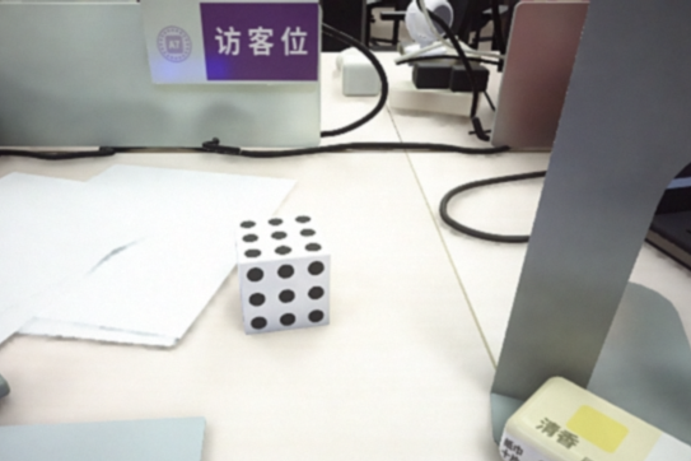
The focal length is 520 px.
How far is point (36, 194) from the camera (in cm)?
51.7
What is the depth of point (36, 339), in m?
0.34
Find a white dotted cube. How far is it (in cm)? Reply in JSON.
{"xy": [270, 279], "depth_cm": 32.3}
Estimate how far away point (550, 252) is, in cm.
24.3
